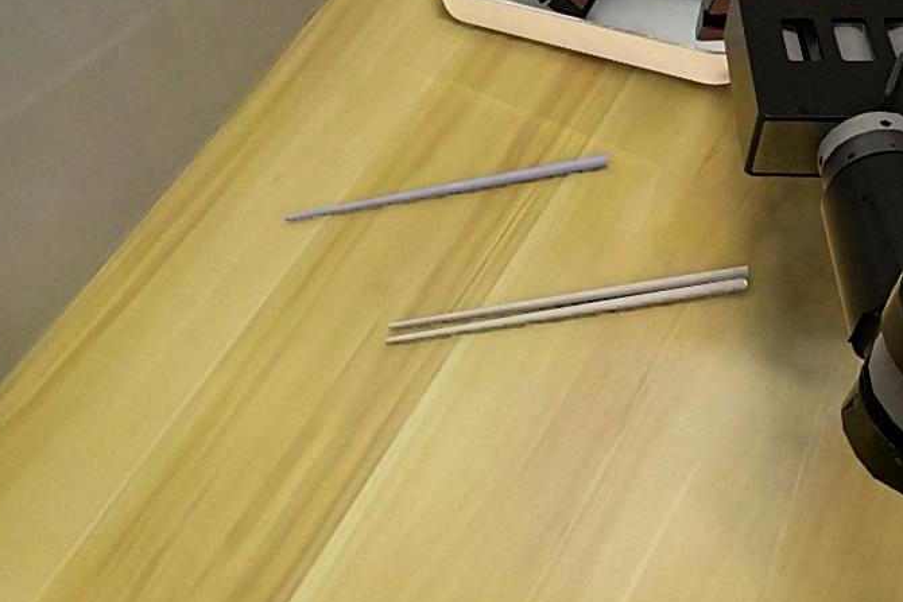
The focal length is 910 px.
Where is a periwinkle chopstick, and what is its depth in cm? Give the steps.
Location: (449, 189)
Edges: (284, 218), (607, 159)
Size in pixels = sqrt((607 - 284)^2 + (218 - 159)^2) = 328 px
True size ≈ 24.9 cm
Depth = focal length * true size / size in pixels = 910 * 24.9 / 328 = 69.1 cm
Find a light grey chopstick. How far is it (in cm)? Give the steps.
Location: (425, 334)
Edges: (384, 341), (746, 283)
Size in pixels = sqrt((746 - 384)^2 + (341 - 283)^2) = 367 px
True size ≈ 25.0 cm
Depth = focal length * true size / size in pixels = 910 * 25.0 / 367 = 62.0 cm
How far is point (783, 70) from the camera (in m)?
0.45
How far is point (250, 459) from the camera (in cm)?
61.4
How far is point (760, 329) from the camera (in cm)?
60.5
